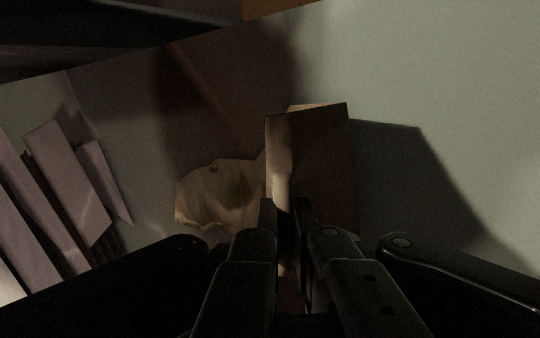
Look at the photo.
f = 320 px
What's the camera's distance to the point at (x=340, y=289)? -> 2.3 inches.
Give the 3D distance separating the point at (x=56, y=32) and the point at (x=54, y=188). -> 6.7 inches.
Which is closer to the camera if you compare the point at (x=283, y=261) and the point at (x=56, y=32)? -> The point at (x=283, y=261).
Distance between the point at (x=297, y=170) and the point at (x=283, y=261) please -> 1.5 inches.
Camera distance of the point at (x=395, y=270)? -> 3.2 inches.
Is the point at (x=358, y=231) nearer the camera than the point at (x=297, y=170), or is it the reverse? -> The point at (x=297, y=170).
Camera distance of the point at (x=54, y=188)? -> 12.4 inches.
